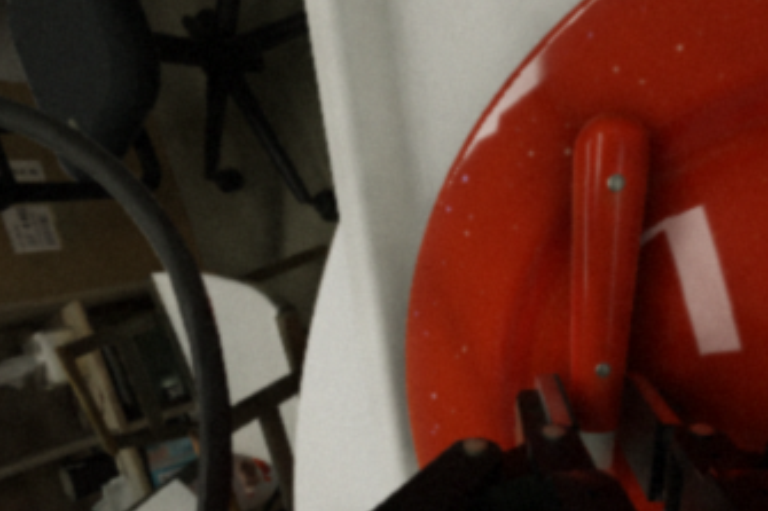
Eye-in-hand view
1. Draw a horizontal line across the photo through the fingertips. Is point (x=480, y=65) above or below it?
above
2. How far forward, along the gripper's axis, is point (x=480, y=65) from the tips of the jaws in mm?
41
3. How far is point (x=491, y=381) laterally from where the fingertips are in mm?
left: 28
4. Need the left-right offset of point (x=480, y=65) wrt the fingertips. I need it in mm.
left: 32
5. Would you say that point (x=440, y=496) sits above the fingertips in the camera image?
no
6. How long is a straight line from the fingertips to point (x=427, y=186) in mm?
98
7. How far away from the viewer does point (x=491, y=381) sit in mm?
187
